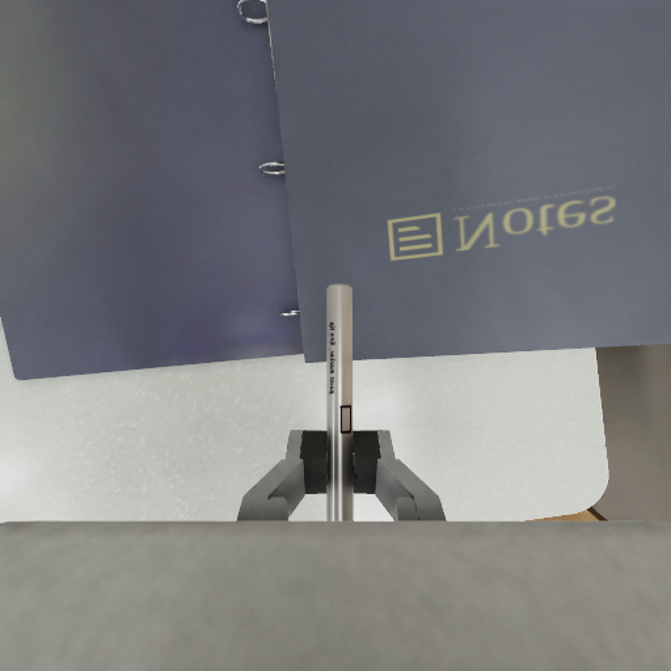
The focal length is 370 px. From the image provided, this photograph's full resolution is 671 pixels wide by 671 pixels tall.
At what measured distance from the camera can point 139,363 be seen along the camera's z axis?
0.311 meters

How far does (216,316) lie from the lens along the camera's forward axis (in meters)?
0.307

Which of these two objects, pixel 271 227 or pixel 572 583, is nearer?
pixel 572 583

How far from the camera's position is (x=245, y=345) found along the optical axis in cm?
31.0

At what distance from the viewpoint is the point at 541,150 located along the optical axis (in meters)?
0.214

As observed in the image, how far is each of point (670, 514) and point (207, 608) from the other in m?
0.513

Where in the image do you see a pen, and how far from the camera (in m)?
(334, 496), 0.140 m

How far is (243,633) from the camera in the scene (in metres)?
0.075

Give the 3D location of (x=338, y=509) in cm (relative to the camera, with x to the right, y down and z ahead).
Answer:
(0.1, 6.5, 13.9)

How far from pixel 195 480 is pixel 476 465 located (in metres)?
0.250

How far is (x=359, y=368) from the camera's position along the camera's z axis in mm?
318

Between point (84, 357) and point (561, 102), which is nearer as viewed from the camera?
point (561, 102)

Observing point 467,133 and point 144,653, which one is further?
point 467,133

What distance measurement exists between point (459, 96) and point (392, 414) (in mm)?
236

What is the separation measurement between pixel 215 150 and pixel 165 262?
0.097 metres

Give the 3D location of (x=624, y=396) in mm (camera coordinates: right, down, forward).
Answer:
(343, 72, 440)

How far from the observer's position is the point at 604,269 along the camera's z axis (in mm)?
216

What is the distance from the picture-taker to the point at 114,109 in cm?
28.6
